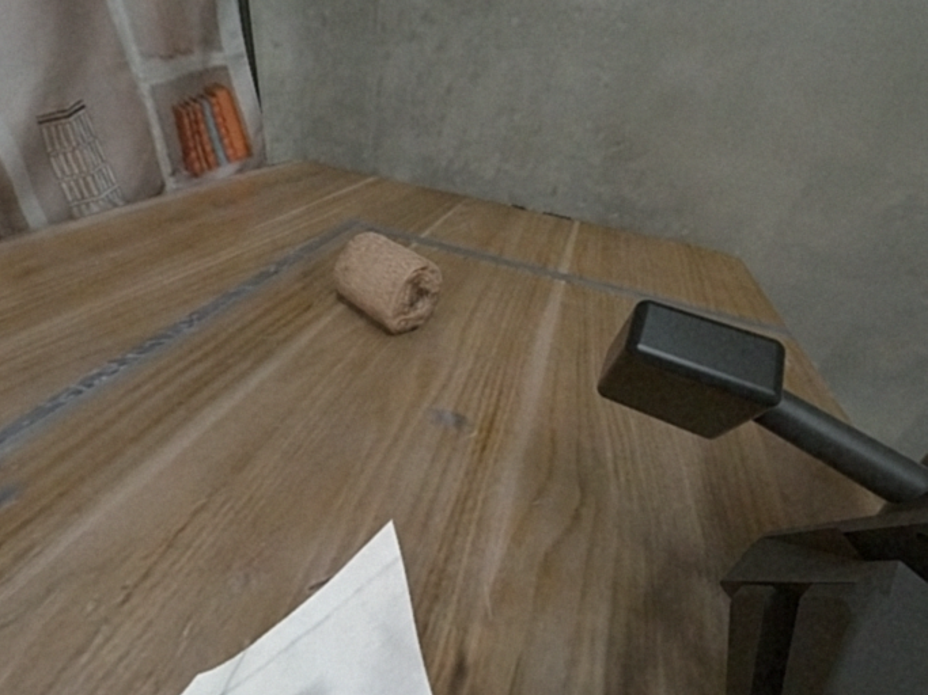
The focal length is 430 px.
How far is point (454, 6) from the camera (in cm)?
62.1
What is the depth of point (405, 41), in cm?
66.6
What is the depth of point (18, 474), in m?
0.22
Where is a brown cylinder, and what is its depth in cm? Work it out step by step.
Location: (370, 276)
Opposite edges: (338, 256), (433, 308)
Size in the image = sqrt((433 - 338)**2 + (308 - 256)**2) = 108 px
Physical size ~ 9.1 cm
Distance = focal length * physical size / size in the image = 430 * 9.1 / 108 = 36.2 cm
